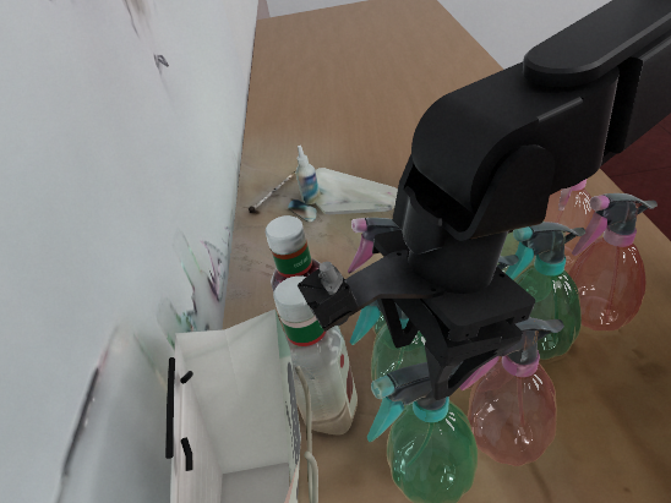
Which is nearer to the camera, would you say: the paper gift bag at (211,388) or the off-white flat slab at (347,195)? the paper gift bag
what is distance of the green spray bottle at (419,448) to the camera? 0.424 m
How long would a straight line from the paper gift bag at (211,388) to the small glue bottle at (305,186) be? 0.499 m
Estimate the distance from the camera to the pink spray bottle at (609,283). 0.546 m
